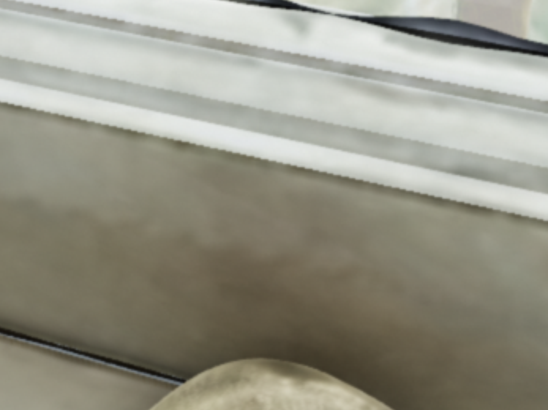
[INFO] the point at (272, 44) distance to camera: 13.8 centimetres
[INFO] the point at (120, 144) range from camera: 13.9 centimetres
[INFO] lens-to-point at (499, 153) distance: 12.4 centimetres
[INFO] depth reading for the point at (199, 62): 13.9 centimetres
